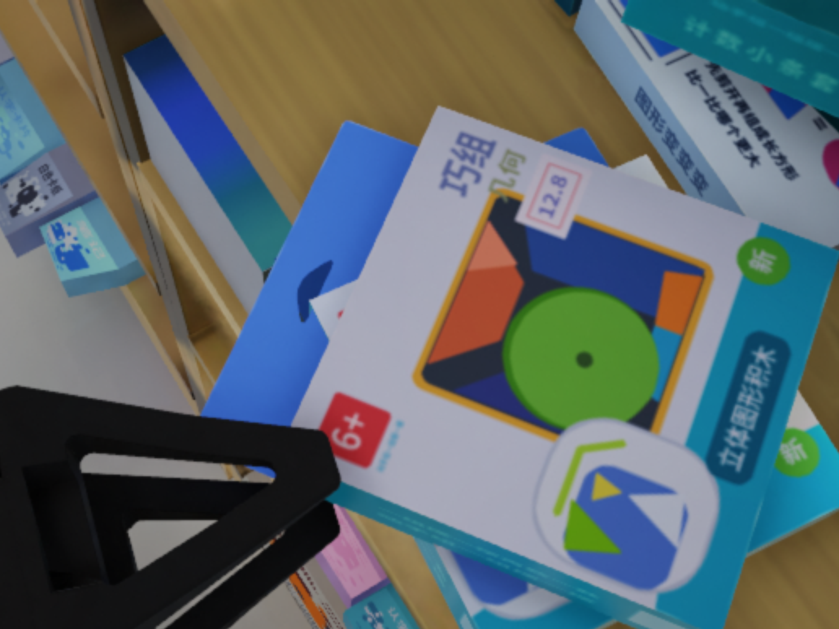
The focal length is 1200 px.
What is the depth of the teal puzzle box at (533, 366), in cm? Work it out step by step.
True size ≈ 15.0 cm
Edges: (271, 271), (777, 455)
Size in the image = √((777 − 271)² + (455 − 271)²) = 538 px
Distance = focal length × true size / size in the image = 1200 × 15.0 / 538 = 33.5 cm
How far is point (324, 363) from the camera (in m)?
0.319
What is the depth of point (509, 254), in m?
0.331
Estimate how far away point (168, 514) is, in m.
0.349
